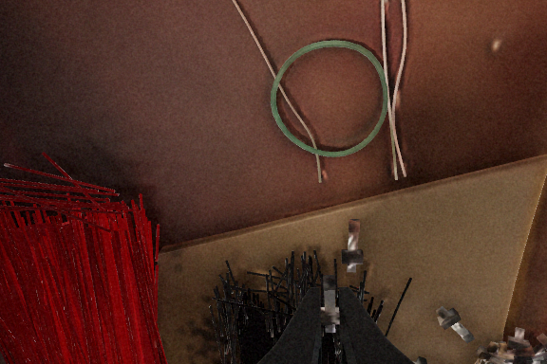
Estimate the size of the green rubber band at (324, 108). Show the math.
Physical size ≈ 3.3 cm
Edge pixels: (304, 149), (357, 44)
Size in the image = √((357 − 304)² + (149 − 44)²) = 118 px
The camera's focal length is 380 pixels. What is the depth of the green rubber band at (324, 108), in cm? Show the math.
Distance = focal length × physical size / size in the image = 380 × 3.3 / 118 = 10.6 cm
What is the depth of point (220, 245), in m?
0.126
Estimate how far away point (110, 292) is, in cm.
13.1
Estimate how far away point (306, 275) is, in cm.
12.5
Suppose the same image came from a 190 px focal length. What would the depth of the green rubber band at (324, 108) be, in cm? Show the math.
Distance = focal length × physical size / size in the image = 190 × 3.3 / 118 = 5.3 cm
